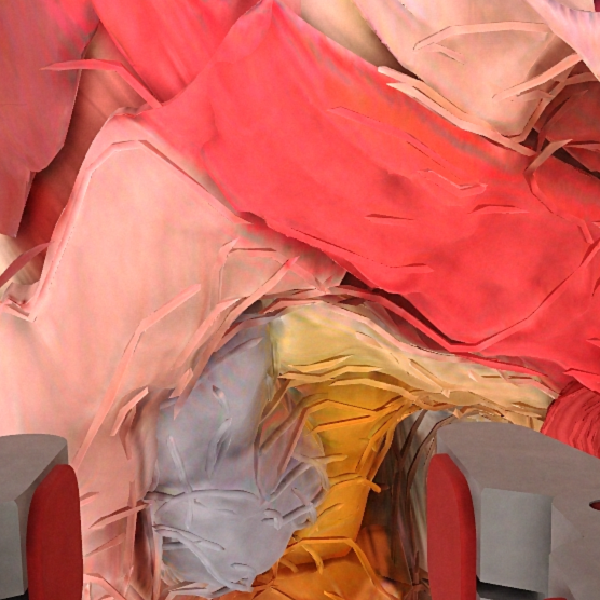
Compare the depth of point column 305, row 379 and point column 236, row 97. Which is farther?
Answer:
Point column 305, row 379
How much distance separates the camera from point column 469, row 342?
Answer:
9.7 inches
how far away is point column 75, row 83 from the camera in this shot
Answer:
9.1 inches
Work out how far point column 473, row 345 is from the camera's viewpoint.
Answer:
9.5 inches
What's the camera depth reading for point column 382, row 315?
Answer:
9.8 inches
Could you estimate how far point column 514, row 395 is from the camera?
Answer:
11.2 inches
